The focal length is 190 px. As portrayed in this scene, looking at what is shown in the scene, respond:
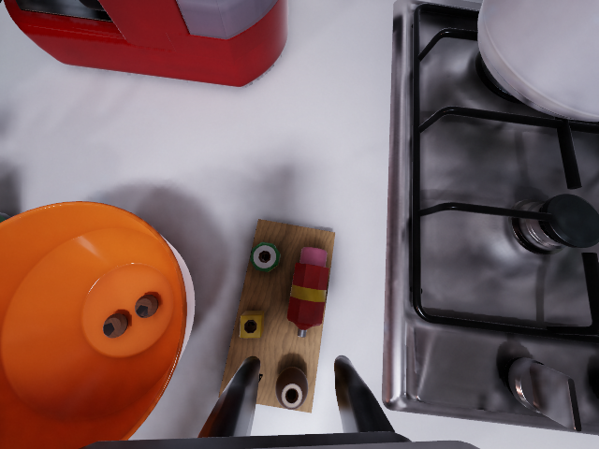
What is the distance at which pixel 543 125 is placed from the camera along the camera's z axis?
189 mm

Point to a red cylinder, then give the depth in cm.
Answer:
(308, 286), 15.0 cm

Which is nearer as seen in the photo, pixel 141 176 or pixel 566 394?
pixel 566 394

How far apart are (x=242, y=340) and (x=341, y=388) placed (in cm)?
9.9

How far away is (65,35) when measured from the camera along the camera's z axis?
188mm

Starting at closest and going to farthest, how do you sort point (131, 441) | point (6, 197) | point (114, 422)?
point (131, 441) < point (114, 422) < point (6, 197)

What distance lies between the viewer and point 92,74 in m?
0.224

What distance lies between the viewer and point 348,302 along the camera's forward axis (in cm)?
18.3

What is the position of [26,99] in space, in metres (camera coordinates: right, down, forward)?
(-0.299, -0.137, 0.213)

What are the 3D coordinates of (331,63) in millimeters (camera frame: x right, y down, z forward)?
(40, -202, 243)

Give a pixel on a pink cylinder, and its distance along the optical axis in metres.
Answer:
(318, 254), 0.158 metres

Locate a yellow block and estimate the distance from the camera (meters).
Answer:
[255,316], 0.154 meters

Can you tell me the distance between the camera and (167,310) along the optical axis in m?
0.171

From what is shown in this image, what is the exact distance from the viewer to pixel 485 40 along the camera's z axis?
0.599 ft

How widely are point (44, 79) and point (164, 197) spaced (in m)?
0.205

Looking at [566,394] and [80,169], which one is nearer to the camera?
[566,394]

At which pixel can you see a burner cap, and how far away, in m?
(573,233), 0.165 m

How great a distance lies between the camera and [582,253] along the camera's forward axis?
6.38 inches

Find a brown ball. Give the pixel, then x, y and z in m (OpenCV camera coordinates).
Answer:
(292,395), at (-0.005, 0.129, 0.146)

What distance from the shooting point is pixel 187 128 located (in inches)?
8.44

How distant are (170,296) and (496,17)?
1.239 ft

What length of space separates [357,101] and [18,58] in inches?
15.57
